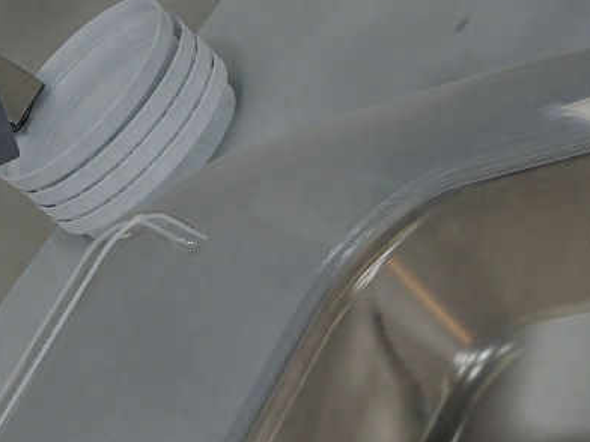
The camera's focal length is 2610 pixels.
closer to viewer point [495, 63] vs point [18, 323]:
point [495, 63]
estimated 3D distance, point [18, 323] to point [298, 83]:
15.1 centimeters
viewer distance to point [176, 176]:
100.0 centimeters
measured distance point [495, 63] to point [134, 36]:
21.7 centimeters
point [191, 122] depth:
99.6 centimeters
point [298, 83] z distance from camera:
99.6 centimeters
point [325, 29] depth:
101.3 centimeters
